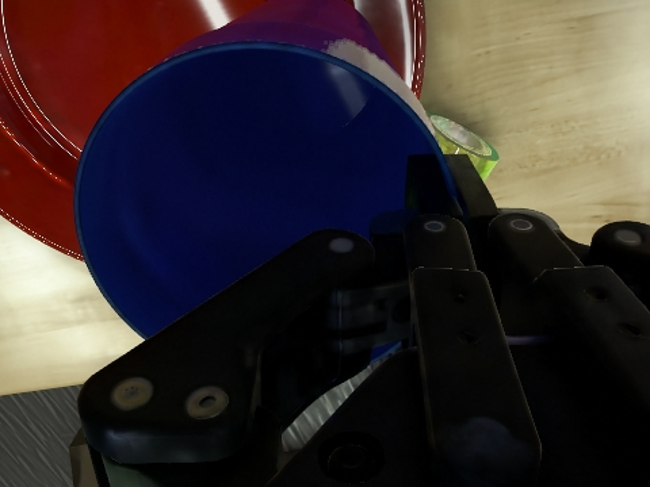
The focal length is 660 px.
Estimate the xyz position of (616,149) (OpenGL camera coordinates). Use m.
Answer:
(0.159, 0.051, -0.356)

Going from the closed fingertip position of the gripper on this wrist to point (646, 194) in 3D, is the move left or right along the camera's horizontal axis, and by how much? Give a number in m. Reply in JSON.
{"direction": "right", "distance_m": 0.154}

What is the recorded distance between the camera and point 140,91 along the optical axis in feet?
0.520

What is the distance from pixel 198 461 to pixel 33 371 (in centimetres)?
41.4

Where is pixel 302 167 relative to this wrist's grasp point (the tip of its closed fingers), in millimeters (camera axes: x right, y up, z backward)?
(-37, 18, -100)

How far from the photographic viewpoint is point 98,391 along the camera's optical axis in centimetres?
8.6

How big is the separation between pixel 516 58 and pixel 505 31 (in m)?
0.015

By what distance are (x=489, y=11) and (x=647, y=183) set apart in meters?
0.135

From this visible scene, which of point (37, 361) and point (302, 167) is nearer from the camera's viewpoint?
point (302, 167)

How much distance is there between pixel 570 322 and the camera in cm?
9.3

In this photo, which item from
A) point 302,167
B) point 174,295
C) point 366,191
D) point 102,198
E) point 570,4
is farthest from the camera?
point 570,4

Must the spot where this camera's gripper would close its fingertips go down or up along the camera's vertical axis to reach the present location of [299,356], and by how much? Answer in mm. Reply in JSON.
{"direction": "down", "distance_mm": 35}

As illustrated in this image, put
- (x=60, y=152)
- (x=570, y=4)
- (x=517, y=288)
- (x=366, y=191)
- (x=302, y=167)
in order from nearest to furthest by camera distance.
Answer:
(x=517, y=288), (x=366, y=191), (x=302, y=167), (x=570, y=4), (x=60, y=152)

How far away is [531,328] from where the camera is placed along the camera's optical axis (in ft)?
0.354

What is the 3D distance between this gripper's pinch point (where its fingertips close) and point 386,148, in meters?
0.071

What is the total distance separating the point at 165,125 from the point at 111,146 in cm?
4.1

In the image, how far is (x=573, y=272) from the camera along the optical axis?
3.96 inches

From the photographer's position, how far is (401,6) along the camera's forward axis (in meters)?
0.301

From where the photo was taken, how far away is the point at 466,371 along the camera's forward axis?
8.1 cm

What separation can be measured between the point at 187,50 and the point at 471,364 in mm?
87

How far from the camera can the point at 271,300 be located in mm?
103

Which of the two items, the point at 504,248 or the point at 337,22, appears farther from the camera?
the point at 337,22

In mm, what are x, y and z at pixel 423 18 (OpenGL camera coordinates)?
(45, 103, -300)

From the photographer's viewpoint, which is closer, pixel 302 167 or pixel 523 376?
pixel 523 376

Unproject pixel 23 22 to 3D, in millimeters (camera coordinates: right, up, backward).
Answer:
(-151, 111, -332)

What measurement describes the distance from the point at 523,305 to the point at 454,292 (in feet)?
0.064

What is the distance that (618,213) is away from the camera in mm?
375
